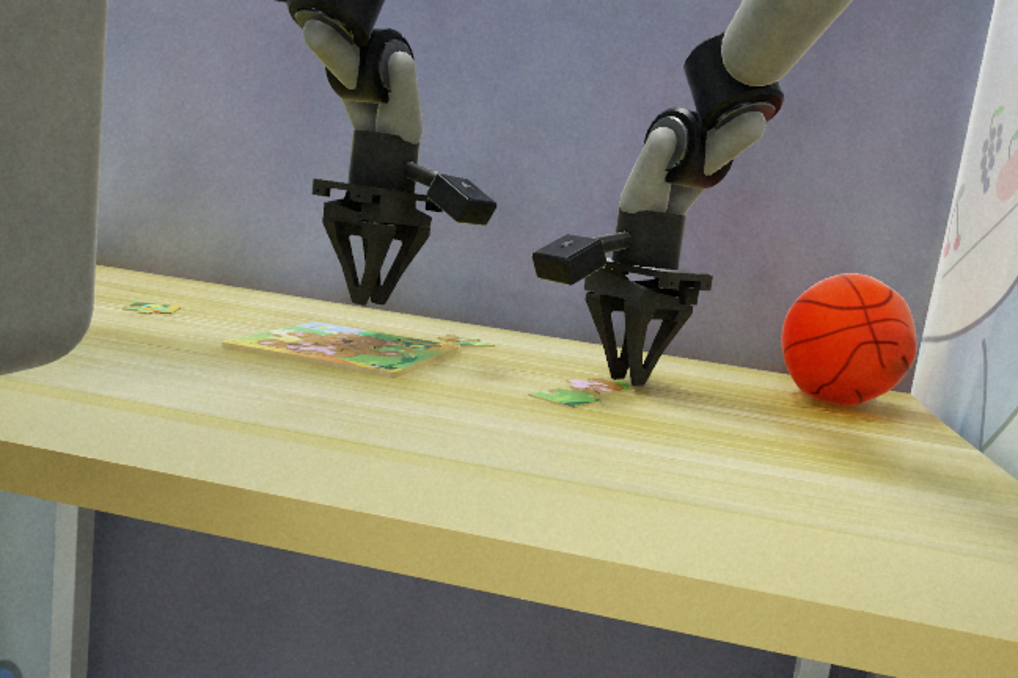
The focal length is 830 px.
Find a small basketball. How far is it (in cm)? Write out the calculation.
Pixel: (827, 327)
Edges: (787, 370), (909, 309)
Apparent size = sqrt((909 - 787)**2 + (370 - 309)**2) = 136 px
True size ~ 11.5 cm
Distance = focal length * true size / apparent size = 830 * 11.5 / 136 = 70.2 cm
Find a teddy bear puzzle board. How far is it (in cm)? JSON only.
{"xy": [377, 361], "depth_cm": 66.1}
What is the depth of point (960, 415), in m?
0.703
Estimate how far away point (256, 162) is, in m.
0.969
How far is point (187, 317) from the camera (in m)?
0.758
